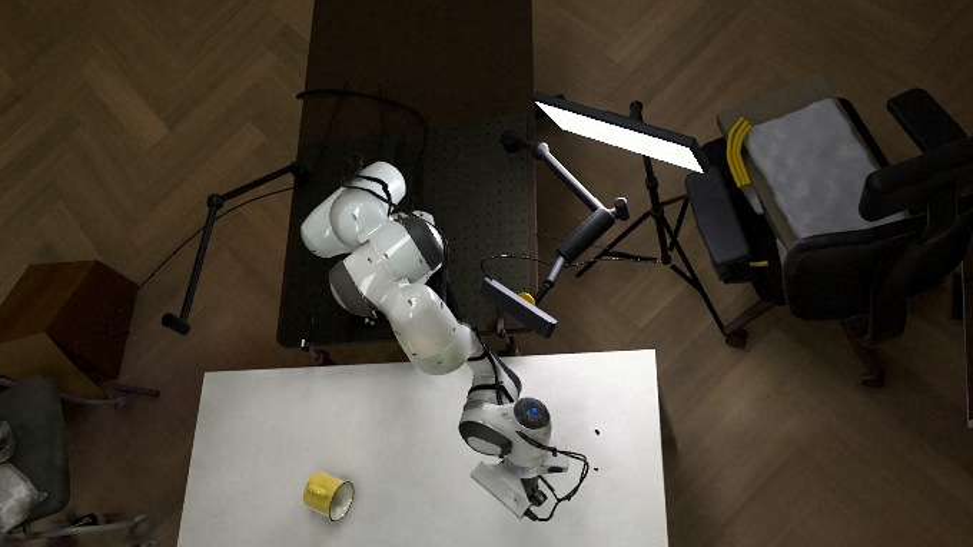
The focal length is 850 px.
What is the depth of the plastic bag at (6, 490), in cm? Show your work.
True size: about 22.5 cm
Edge pixels: (6, 462), (6, 532)
Size in pixels = 532 - 462 = 70 px
Distance = focal length * true size / size in pixels = 850 * 22.5 / 70 = 273.2 cm
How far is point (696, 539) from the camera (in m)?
2.44
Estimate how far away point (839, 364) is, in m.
2.52
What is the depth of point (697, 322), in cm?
269.9
